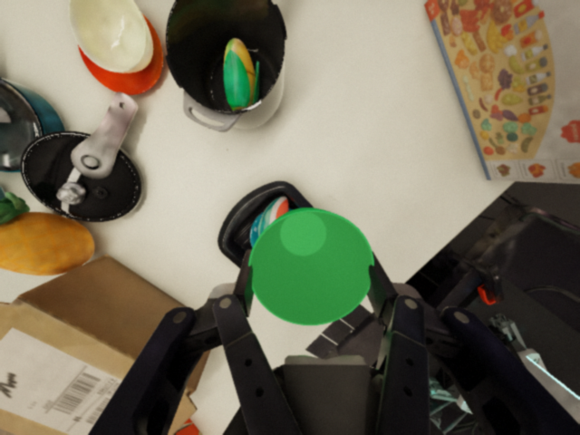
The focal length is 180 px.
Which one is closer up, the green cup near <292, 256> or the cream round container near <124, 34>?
the green cup
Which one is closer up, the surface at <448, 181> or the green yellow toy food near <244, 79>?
the green yellow toy food near <244, 79>
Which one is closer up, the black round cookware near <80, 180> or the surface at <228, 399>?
the black round cookware near <80, 180>
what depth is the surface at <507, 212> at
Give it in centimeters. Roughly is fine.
34 cm
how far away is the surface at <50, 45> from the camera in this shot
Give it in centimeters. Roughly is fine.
23 cm
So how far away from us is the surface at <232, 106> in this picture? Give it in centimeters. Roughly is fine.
23 cm
